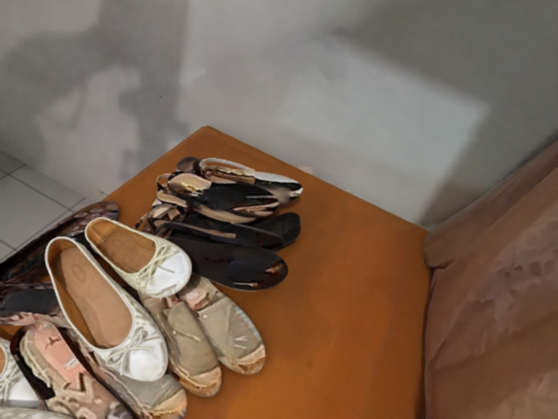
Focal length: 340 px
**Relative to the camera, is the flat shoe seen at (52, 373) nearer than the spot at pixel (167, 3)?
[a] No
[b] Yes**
[b] Yes

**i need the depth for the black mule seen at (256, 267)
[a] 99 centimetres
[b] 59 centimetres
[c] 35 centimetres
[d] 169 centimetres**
[b] 59 centimetres

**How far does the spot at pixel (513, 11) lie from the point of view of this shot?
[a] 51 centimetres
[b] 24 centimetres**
[a] 51 centimetres

